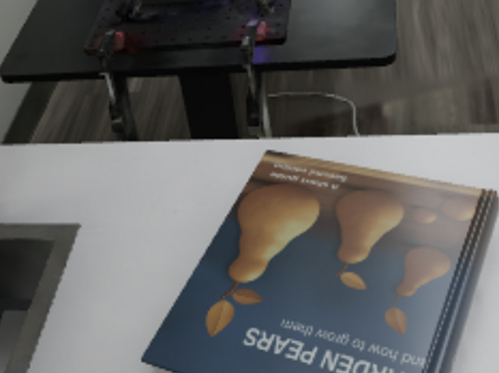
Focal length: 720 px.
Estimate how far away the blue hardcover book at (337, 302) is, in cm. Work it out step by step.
Real span ≈ 19.6 cm
Endpoints: (199, 262), (462, 339)
Span in the image = √((462 − 199)² + (339 − 262)²) = 274 px
Depth = focal length × real span / span in the image = 720 × 19.6 / 274 = 51.5 cm
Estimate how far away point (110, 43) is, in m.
1.05
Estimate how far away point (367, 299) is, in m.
0.51
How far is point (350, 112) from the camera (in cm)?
208.7
